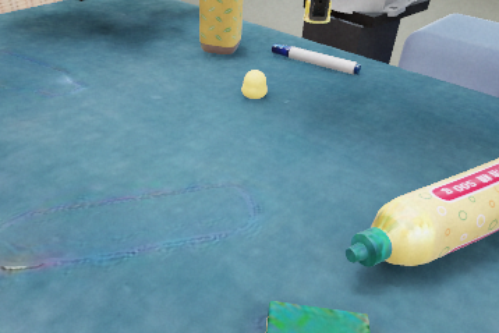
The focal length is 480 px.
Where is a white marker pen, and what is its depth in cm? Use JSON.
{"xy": [303, 53], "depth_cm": 74.9}
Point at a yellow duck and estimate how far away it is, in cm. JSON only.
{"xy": [254, 84], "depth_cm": 63.3}
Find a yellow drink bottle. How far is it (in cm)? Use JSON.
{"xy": [229, 17], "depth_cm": 72.8}
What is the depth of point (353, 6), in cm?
91.4
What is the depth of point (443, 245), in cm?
37.8
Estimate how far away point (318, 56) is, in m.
0.737
